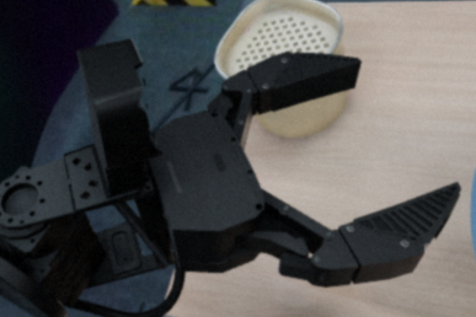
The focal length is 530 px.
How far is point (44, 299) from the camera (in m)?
0.291
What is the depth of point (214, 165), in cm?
30.2
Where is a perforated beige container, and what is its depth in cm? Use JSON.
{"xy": [326, 23], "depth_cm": 66.7}
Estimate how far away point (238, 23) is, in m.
0.698
